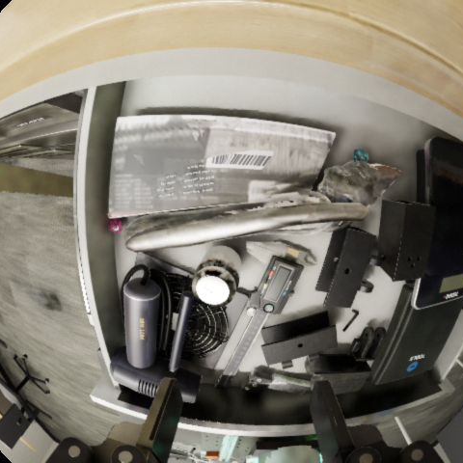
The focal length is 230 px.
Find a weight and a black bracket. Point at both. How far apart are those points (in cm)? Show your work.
Weight: at (222, 285), depth ≈ 16.5 cm
Black bracket: at (355, 253), depth ≈ 18.6 cm
Gap across the image ≈ 11.8 cm
Depth gap = 18.6 - 16.5 = 2.1 cm
Straight-line distance = √(gap across the image² + depth gap²) = √(11.8² + 2.1²) = 12.0 cm
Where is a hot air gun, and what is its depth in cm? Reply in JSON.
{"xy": [138, 374], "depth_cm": 20.1}
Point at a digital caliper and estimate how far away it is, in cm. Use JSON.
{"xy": [283, 260], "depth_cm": 21.4}
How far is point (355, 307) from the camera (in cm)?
23.6
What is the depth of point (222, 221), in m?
0.169
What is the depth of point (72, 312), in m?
1.169
